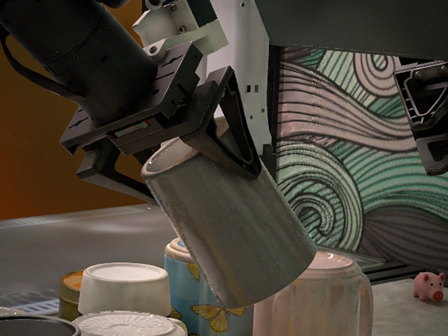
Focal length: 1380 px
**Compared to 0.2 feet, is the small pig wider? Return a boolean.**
False

